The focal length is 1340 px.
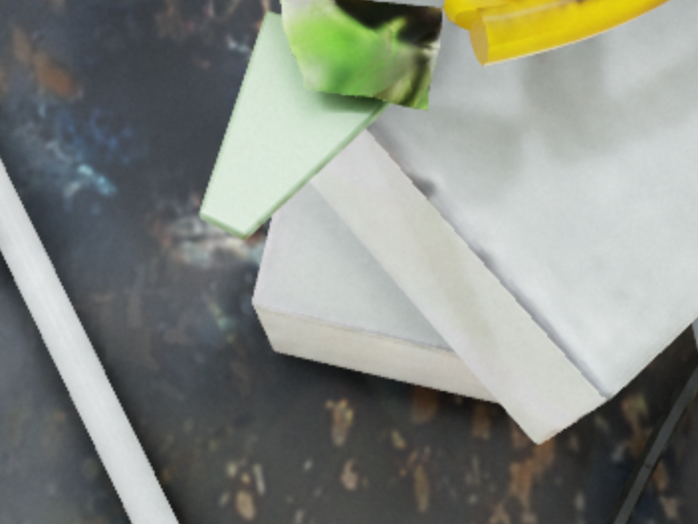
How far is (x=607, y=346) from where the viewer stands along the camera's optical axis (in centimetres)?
20.8

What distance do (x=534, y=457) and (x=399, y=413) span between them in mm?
37

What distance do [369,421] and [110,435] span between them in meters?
0.067

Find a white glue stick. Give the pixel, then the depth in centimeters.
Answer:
(44, 304), 34.8 centimeters

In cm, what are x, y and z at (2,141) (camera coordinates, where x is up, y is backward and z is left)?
(3.3, -36.9, 9.5)

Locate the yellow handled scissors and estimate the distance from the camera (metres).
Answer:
(320, 54), 0.181 metres

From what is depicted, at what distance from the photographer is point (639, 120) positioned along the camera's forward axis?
0.707 ft

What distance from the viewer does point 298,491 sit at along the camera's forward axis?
0.348 metres

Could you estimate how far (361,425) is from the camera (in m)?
0.351

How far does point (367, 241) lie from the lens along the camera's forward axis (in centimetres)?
28.5

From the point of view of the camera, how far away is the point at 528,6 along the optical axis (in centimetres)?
18.3

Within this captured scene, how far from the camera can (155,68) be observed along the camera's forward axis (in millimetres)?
374

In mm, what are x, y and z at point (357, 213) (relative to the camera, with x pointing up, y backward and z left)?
(10, -273, -2)

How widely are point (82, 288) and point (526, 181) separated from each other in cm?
17.8

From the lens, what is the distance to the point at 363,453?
350mm
